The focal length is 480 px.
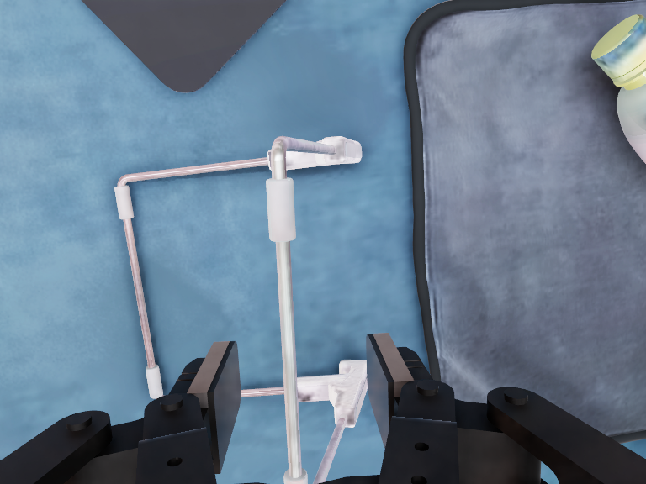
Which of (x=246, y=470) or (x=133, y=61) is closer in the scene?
(x=133, y=61)

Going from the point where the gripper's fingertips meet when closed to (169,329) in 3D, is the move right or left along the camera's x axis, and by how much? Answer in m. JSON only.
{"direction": "left", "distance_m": 0.095}

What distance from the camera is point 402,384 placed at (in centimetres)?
11.9

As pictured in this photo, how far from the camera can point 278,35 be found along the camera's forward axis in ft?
0.955

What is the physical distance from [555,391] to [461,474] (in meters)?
0.273

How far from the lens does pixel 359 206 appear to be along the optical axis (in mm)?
313

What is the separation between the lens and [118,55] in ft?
0.940

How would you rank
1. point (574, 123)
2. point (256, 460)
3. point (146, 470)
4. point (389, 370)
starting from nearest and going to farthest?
point (146, 470), point (389, 370), point (574, 123), point (256, 460)

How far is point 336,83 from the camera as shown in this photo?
0.979 feet

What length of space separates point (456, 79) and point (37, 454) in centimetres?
28.3

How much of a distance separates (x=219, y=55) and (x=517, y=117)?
0.187m

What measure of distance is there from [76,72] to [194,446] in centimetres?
27.2

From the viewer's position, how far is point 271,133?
0.987ft

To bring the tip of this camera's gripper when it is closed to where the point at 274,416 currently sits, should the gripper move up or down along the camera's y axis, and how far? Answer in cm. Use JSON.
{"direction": "down", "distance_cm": 8.0}

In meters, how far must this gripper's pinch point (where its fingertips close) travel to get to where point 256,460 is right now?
0.223

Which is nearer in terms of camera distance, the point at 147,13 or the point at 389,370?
the point at 389,370

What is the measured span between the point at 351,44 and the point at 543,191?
0.506ft

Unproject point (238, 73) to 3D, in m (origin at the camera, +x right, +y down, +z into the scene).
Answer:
(-0.051, -0.102, 0.293)

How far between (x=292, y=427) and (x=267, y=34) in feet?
0.746

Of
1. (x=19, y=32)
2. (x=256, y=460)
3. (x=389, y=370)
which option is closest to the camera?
(x=389, y=370)

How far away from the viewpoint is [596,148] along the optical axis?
0.311 m

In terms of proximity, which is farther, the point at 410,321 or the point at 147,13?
the point at 410,321

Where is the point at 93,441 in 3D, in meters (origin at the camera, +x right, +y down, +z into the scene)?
(-0.047, 0.041, 0.099)

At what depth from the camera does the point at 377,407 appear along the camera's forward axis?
0.139 m

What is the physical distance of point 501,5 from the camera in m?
0.292

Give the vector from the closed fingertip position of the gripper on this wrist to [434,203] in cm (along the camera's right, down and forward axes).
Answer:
(7.8, -6.5, 15.8)

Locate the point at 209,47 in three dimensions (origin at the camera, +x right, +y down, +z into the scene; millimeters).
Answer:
(-67, -115, 287)
